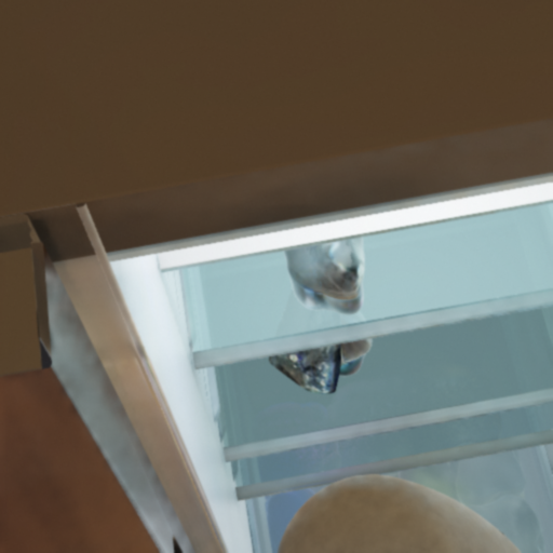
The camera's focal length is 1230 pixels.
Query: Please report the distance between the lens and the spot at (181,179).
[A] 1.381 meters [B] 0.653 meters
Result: [B]
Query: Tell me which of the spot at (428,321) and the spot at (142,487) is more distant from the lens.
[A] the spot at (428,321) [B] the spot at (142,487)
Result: [A]
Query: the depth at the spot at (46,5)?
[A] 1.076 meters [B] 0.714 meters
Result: [B]
